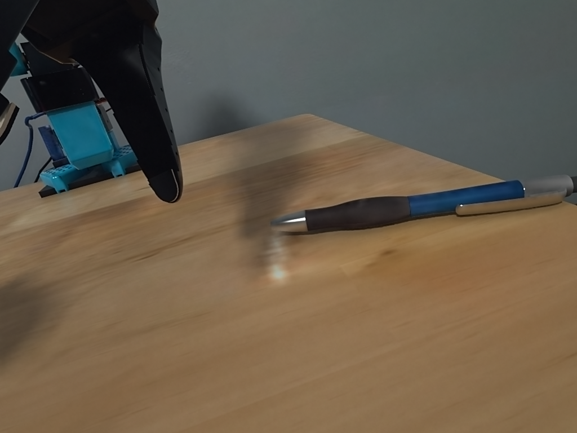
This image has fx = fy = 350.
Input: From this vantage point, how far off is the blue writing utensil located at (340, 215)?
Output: 15.6cm, roughly.
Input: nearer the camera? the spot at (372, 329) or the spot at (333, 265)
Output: The spot at (372, 329) is in front.
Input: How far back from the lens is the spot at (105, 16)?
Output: 12.1cm, roughly.
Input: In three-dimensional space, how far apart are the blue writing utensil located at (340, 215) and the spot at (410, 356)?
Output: Straight line: 7.3cm.
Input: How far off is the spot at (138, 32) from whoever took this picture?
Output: 13.0cm from the camera.
